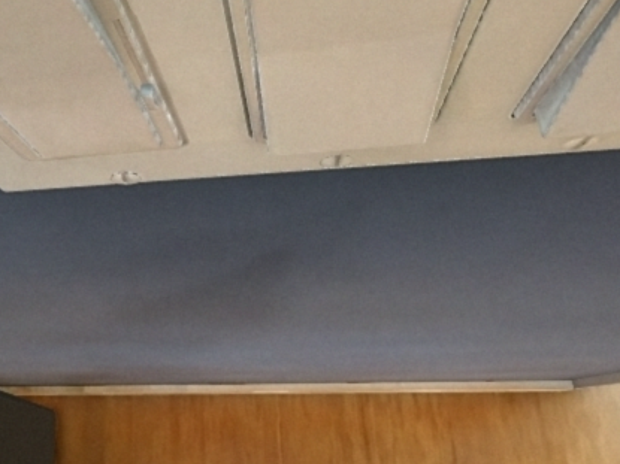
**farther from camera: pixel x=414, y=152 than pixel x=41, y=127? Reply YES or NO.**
YES

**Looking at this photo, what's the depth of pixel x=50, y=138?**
11.3 cm

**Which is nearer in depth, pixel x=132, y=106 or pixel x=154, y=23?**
pixel x=154, y=23

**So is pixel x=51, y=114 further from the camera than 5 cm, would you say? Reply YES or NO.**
YES

